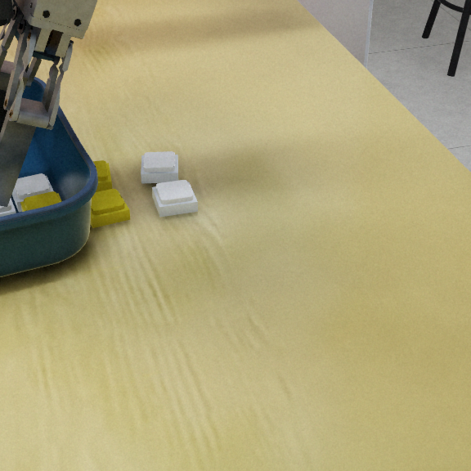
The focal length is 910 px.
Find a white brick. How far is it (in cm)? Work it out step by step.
Position in the image: (168, 200)
Endpoints: (153, 200), (194, 195)
Span in pixels = √((194 − 153)² + (200 − 195)²) = 41 px
Physical span ≈ 3.4 cm
Depth = focal length × physical span / span in pixels = 910 × 3.4 / 41 = 75.5 cm
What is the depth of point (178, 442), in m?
0.53
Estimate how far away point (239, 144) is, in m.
0.82
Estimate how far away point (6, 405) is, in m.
0.56
